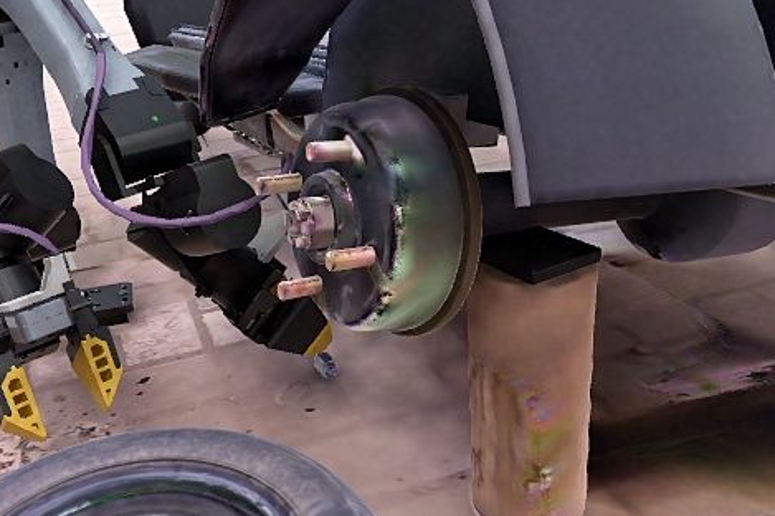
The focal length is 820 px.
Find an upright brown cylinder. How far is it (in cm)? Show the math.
Pixel: (514, 406)
Edges: (469, 399), (589, 401)
Apparent size = sqrt((589 - 469)^2 + (401 - 399)^2) = 120 px
True size: about 8.2 cm
Distance = focal length * true size / apparent size = 820 * 8.2 / 120 = 56.0 cm
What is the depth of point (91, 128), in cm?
63.7
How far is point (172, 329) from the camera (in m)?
0.95
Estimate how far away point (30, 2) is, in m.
0.69
